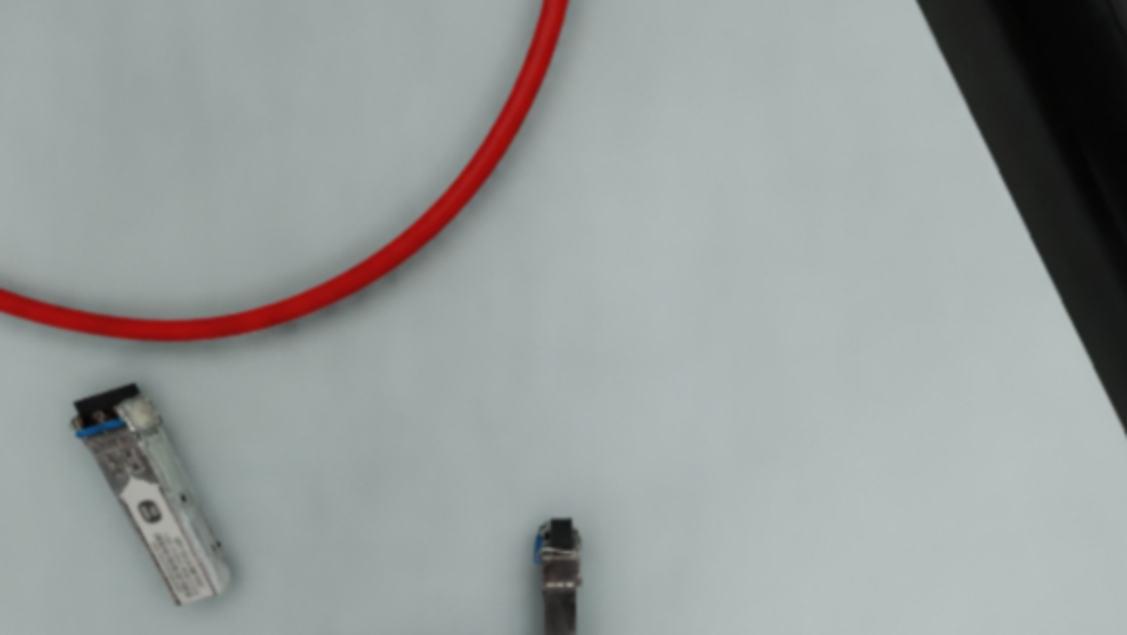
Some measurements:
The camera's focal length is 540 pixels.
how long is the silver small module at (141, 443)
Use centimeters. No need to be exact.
6
